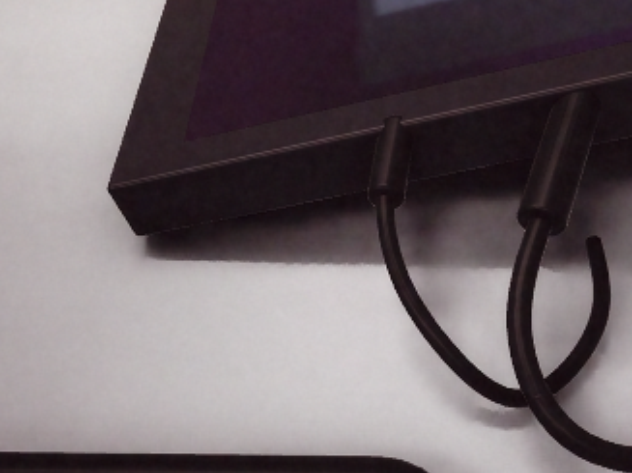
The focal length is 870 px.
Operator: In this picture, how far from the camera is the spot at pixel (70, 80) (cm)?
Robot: 23.9 cm
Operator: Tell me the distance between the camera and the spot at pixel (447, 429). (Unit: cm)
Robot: 15.1 cm
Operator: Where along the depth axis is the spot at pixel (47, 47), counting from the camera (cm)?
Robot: 25.2 cm
